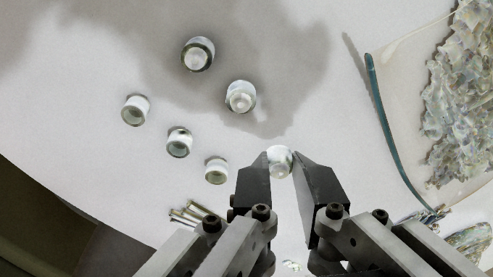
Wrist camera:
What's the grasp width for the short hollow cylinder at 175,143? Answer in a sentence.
I'd estimate 1.4cm.
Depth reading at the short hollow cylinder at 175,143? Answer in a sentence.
Its depth is about 14.7cm.
